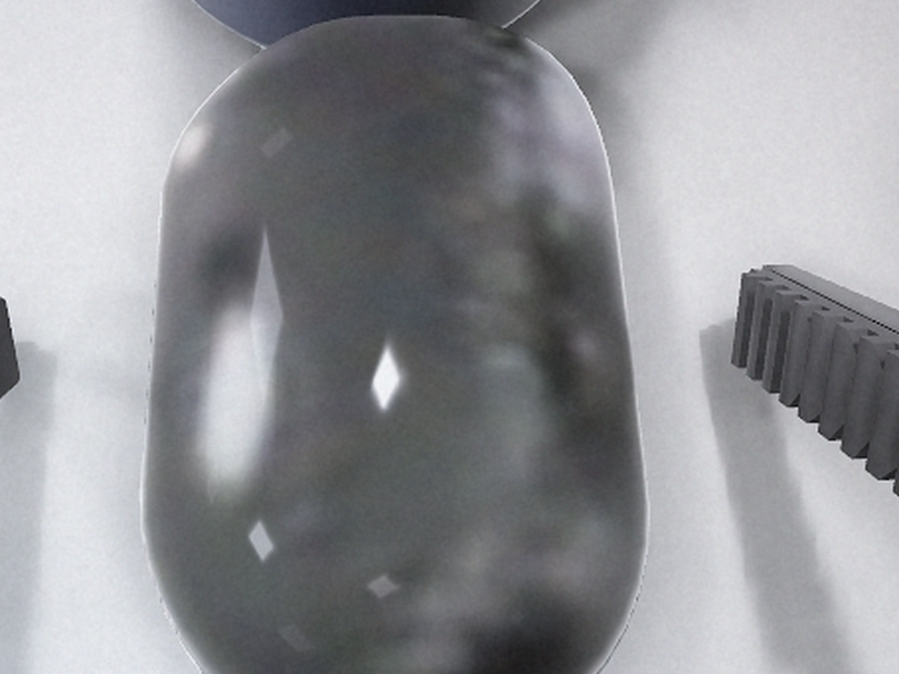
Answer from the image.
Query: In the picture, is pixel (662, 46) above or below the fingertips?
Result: Above
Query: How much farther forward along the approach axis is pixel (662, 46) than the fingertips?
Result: Approximately 38 mm
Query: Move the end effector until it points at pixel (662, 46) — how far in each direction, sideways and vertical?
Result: 47 mm to the right / 35 mm up
